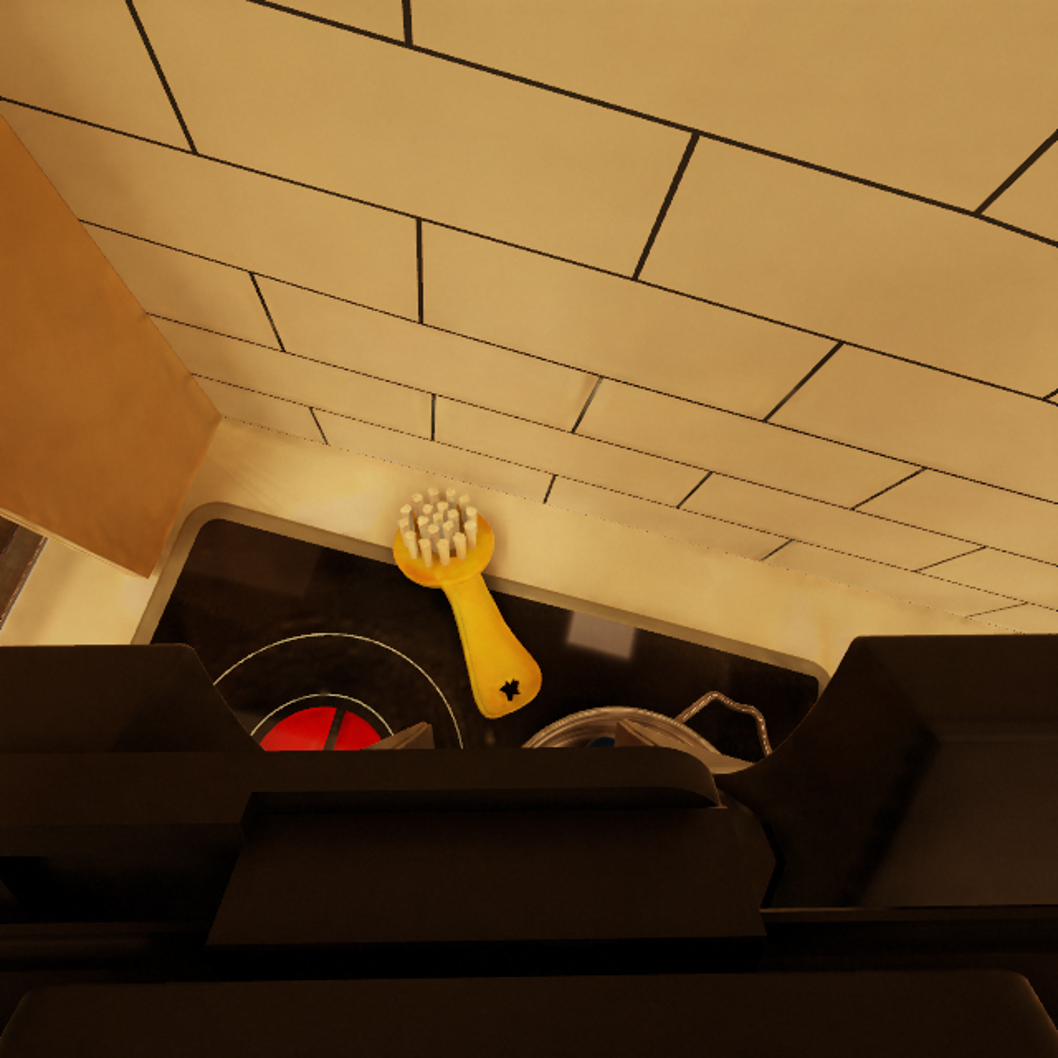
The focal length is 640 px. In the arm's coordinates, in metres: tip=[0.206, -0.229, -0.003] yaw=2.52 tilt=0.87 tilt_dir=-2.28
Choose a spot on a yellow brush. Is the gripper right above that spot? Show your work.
Yellow brush: at (458, 562)
Going straight down, the gripper lands at: (497, 732)
Error right in the picture: about -0.017 m
Error up in the picture: about 0.064 m
Picture right, in the arm's axes = (cos(yaw), sin(yaw)) = (cos(2.52), sin(2.52)) = (-0.813, 0.582)
Picture up, in the arm's axes = (-sin(yaw), cos(yaw)) = (-0.582, -0.813)
Move = error right * picture right + error up * picture up = -0.017 * (-0.813, 0.582) + 0.064 * (-0.582, -0.813) = (-0.023, -0.062) m
Goal = tip + move = (0.206, -0.229) + (-0.023, -0.062) = (0.183, -0.291) m
Distance to move = sqrt((-0.023)^2 + (-0.062)^2) = 0.066 m
Lined up (within 0.02 m)? 0.066 >= 0.02, so no
